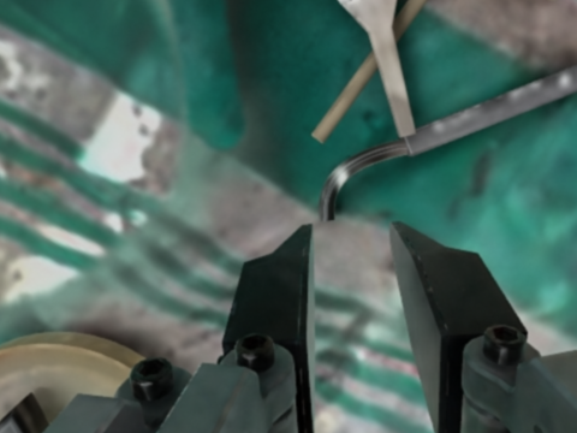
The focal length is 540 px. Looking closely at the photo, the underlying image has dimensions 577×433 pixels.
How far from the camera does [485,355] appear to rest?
0.070 meters

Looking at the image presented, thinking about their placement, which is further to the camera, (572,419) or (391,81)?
(391,81)

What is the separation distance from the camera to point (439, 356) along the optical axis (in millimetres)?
80

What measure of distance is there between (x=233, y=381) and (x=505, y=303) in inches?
1.87

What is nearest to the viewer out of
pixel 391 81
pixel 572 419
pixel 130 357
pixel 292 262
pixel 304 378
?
pixel 572 419

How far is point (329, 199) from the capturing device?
19.6 cm

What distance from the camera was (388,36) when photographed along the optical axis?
7.15 inches

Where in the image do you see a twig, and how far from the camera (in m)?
[354, 85], 0.190 m

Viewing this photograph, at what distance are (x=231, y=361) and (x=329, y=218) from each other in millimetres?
126

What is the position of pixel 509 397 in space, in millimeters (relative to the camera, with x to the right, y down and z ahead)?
(27, 22, 65)

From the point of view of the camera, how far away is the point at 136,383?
67 millimetres

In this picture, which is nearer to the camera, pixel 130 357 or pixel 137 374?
pixel 137 374

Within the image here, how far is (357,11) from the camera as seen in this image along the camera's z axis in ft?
0.588

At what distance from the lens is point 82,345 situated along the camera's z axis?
0.656 feet

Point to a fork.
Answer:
(364,0)

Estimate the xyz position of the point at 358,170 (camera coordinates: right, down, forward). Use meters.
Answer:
(0.026, -0.017, 0.196)

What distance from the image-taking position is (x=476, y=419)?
7.1 cm

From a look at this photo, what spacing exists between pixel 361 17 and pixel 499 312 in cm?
12.7
